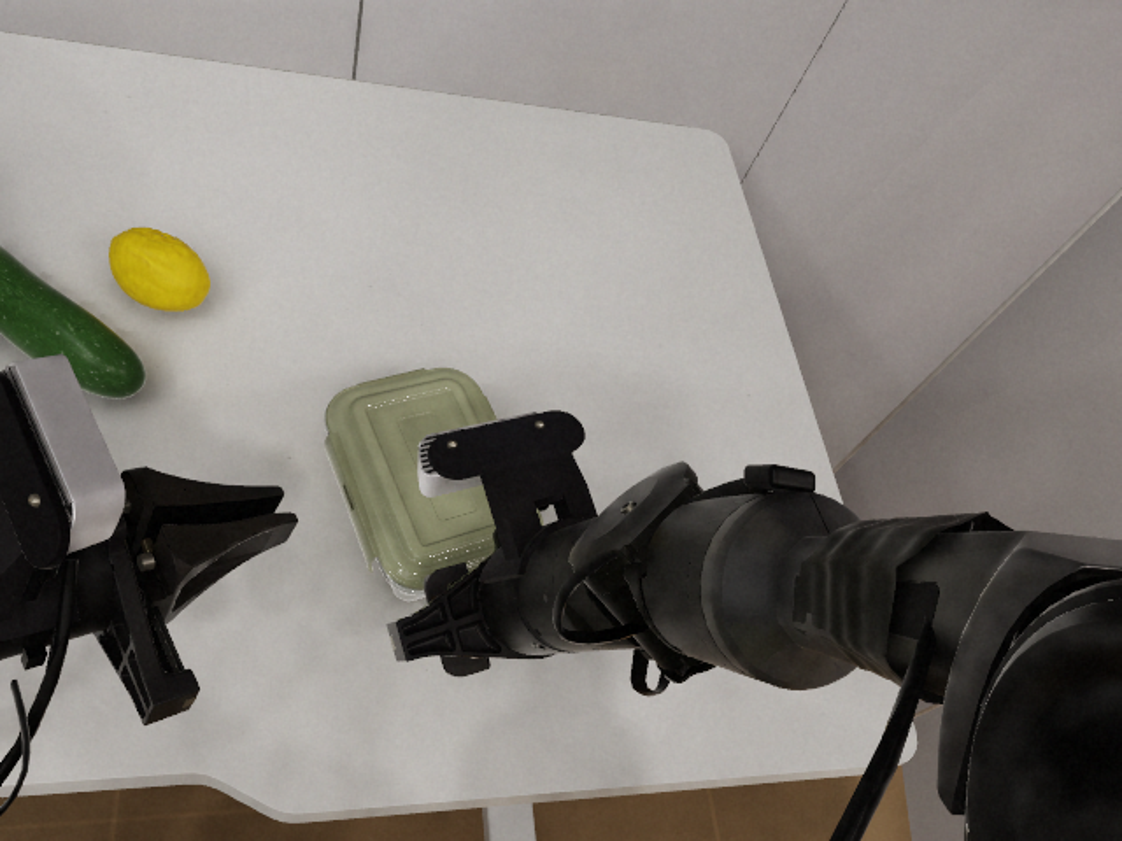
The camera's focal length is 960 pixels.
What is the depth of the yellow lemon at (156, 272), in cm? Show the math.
Physical size ≈ 5.0 cm
Opposite edges: (144, 306), (171, 236)
Size in pixels = √((171 − 144)² + (306 − 236)²) = 75 px
Depth = focal length × physical size ÷ size in pixels = 960 × 5.0 ÷ 75 = 64.0 cm
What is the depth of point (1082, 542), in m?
0.160
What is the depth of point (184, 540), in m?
0.407
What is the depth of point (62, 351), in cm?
57.3
